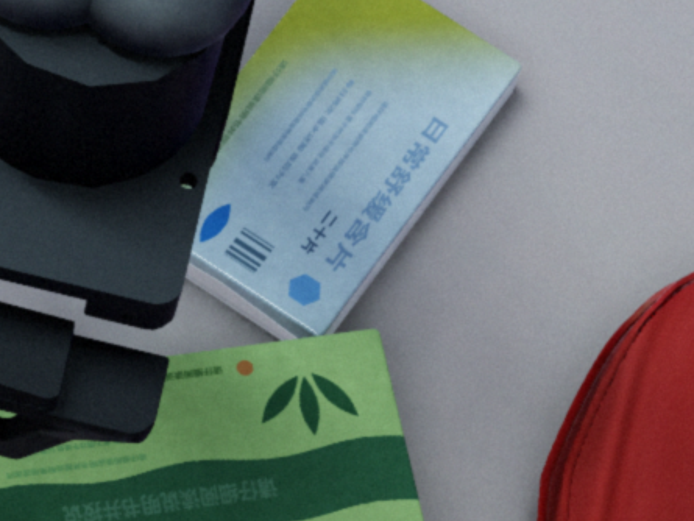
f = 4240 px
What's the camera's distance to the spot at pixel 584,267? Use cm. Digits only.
118
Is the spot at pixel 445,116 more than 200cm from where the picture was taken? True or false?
False
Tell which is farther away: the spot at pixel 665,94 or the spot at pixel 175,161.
spot at pixel 665,94
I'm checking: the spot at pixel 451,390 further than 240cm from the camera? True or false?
False
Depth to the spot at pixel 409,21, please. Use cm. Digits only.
119
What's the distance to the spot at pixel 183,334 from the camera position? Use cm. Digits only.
115
